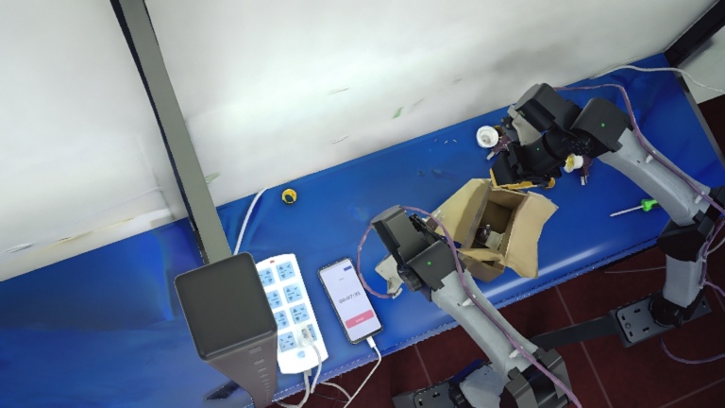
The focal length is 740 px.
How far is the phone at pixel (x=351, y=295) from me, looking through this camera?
1.50 m
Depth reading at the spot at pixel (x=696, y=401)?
2.32 m
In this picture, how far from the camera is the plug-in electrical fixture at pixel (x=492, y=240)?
1.53 m
